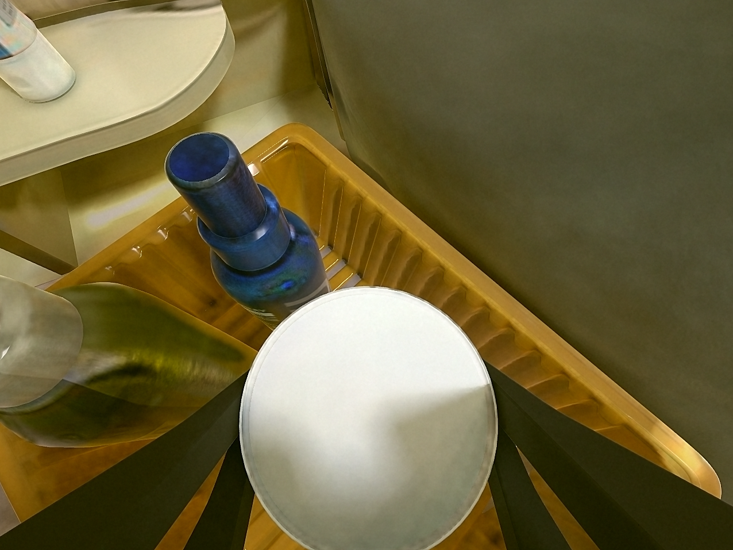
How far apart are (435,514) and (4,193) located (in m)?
0.29

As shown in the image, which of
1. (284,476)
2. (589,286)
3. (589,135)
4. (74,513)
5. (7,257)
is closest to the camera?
(74,513)

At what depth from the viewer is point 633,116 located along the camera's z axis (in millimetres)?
105

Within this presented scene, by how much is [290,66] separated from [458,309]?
9.55 inches

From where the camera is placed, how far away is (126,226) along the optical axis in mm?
257

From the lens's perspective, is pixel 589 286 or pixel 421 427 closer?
pixel 421 427

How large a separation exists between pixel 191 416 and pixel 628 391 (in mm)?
184

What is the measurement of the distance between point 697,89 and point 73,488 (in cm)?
26.2

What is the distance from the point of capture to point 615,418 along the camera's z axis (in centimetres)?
14.8

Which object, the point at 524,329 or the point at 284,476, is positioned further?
the point at 524,329

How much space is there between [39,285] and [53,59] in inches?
5.95

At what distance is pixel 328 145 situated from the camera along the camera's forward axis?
0.20 metres

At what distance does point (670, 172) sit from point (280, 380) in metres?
0.13

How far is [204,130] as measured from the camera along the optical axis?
0.948ft

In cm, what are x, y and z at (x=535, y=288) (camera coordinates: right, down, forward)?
(7.8, 0.6, 15.8)

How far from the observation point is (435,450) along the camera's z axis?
0.08 meters

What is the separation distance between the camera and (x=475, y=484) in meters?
0.08

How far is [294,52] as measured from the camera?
27.5 centimetres

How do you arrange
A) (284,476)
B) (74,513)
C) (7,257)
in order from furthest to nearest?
(7,257), (284,476), (74,513)

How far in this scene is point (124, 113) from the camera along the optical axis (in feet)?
0.54

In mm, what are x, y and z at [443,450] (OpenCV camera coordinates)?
(18, 41, 80)

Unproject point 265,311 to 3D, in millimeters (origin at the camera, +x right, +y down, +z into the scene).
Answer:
(-41, 15, 139)

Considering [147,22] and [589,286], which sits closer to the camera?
[589,286]
